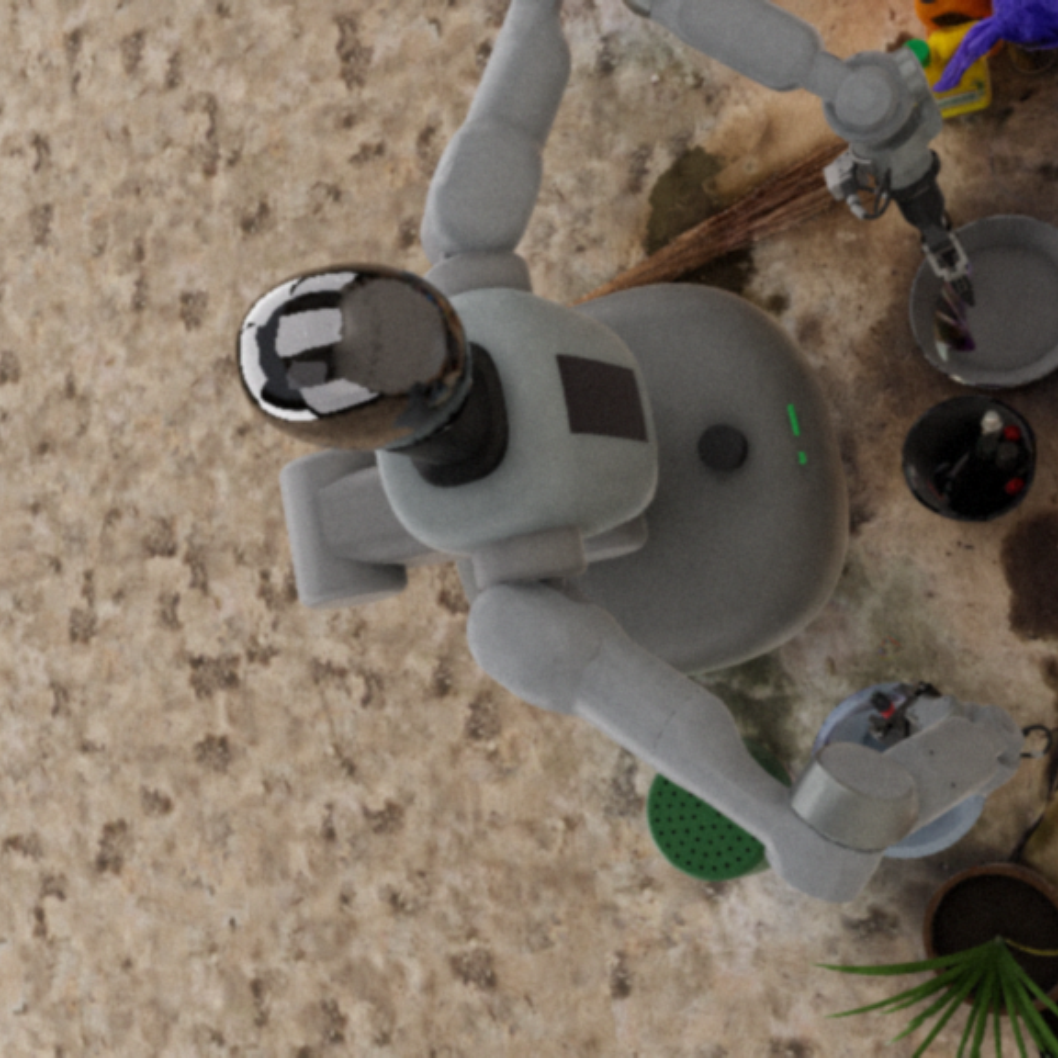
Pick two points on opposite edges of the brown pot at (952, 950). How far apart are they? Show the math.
Physical size ≈ 21.1 cm
Opposite edges: (968, 869), (968, 1035)
Size in pixels = 1035 − 869 = 166 px
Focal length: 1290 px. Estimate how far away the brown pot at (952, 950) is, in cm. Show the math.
Depth = focal length × physical size ÷ size in pixels = 1290 × 21.1 ÷ 166 = 164.0 cm
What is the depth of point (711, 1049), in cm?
194.0
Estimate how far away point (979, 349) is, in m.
1.829
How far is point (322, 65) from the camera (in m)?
2.350
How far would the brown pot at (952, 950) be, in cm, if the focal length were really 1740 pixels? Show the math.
Depth = focal length × physical size ÷ size in pixels = 1740 × 21.1 ÷ 166 = 221.2 cm
